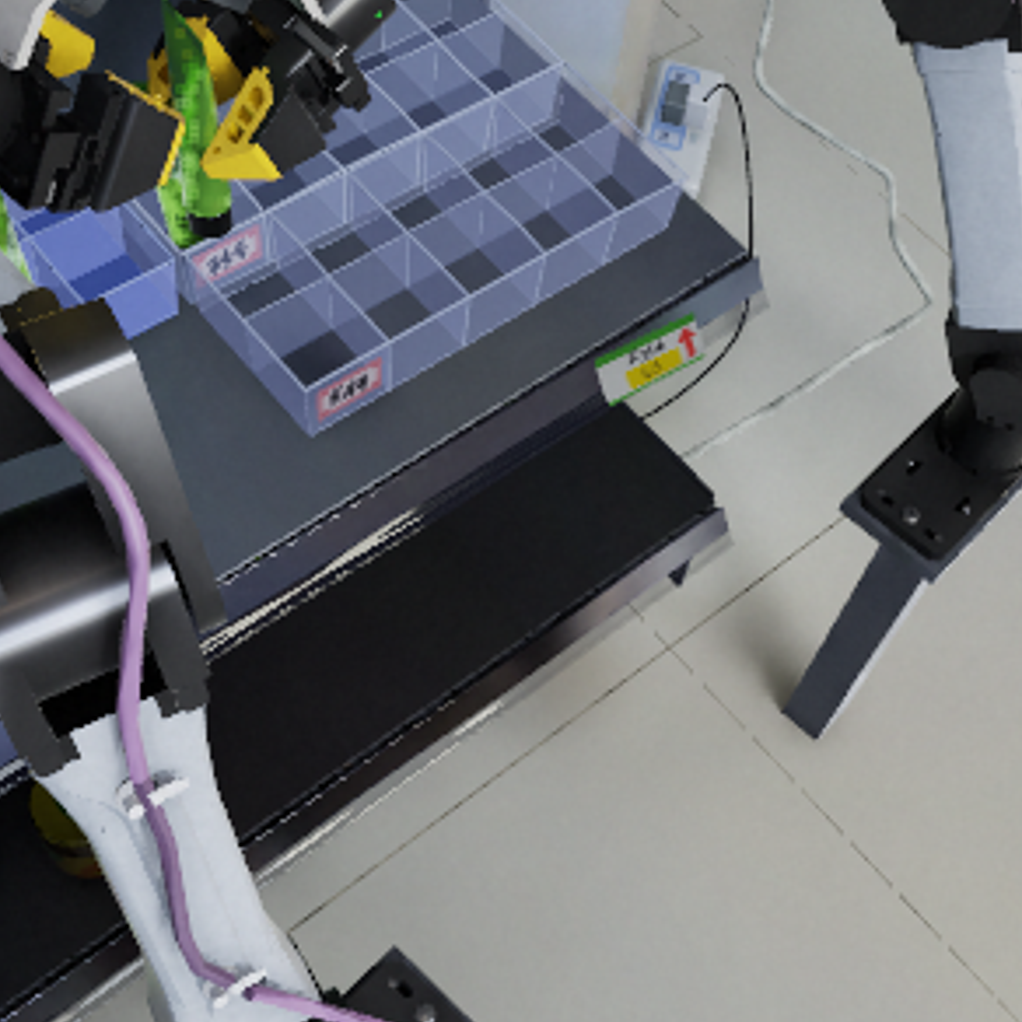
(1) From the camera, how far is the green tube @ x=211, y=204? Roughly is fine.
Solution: 85 centimetres
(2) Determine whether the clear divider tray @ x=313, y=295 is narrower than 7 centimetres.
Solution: No
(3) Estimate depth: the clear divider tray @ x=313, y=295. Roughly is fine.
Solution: 94 centimetres
